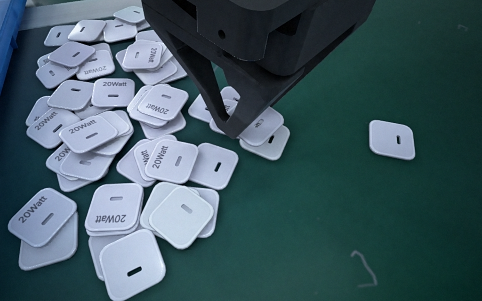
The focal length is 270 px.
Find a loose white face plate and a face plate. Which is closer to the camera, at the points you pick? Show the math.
Loose white face plate: pixel (119, 254), depth ~ 15.1 cm
Face plate: pixel (121, 34), depth ~ 25.8 cm
Comparison: 15.1 < 25.8
Answer: loose white face plate
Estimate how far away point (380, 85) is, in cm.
23.0
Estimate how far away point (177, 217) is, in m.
0.160
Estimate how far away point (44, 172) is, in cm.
18.4
